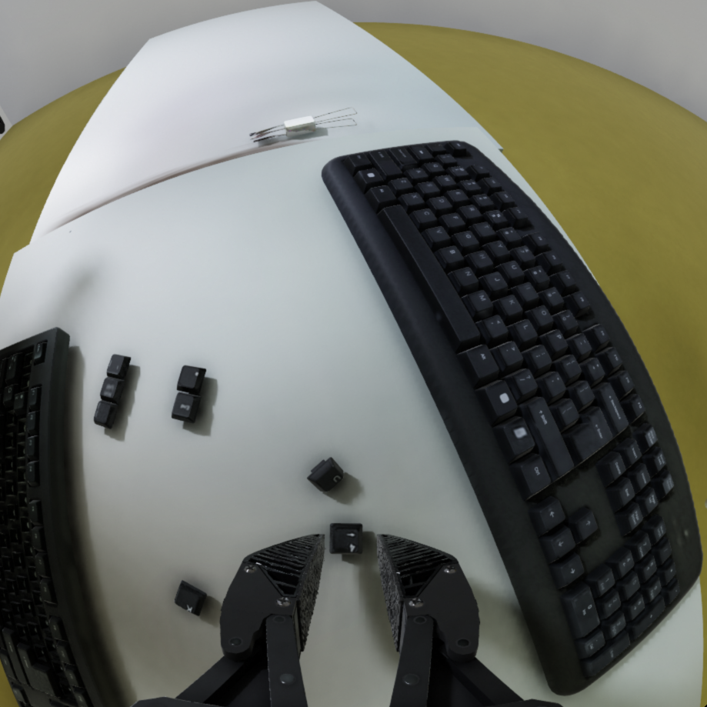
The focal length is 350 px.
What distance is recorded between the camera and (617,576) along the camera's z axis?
13.5 centimetres

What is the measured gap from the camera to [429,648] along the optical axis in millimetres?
67

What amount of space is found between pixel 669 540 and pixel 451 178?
326mm

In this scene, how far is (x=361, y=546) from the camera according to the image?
16.9cm

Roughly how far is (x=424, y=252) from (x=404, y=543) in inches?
6.73

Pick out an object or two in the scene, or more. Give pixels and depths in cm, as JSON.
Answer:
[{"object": "black keyboard", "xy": [520, 352], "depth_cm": 19.7}, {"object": "black keycap", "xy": [338, 541], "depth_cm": 16.6}, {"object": "white block", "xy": [301, 128], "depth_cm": 35.1}]

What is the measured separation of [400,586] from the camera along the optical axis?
100mm

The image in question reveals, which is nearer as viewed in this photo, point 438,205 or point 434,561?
point 434,561

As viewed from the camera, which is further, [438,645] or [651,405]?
[651,405]

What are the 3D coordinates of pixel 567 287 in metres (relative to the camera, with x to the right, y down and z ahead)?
(0.153, -0.047, 0.211)

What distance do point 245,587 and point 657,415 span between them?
0.274 metres

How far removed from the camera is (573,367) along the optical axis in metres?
0.187

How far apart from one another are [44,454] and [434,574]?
9.83 inches

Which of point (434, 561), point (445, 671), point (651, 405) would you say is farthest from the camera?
point (651, 405)

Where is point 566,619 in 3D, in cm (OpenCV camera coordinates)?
(12.4, 15.6, 13.2)

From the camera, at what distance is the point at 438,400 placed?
7.64 inches

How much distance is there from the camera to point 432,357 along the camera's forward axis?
19.8 cm

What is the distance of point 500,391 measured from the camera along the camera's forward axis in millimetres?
180
